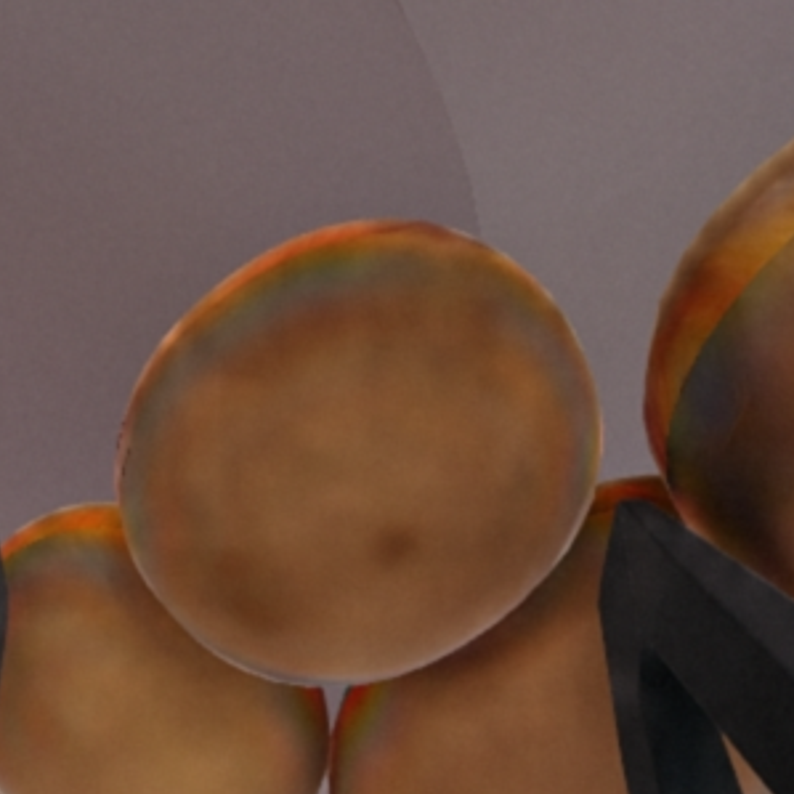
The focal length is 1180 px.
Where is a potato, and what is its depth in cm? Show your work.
Position in the image: (378, 484)
Opposite edges: (159, 602), (557, 303)
Apparent size = √((557 − 159)² + (602 − 303)²) = 498 px
Actual size ≈ 5.3 cm
Depth = focal length × actual size ÷ apparent size = 1180 × 5.3 ÷ 498 = 12.6 cm
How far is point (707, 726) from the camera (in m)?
0.106
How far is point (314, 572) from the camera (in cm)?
11.8
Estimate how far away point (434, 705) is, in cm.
14.8
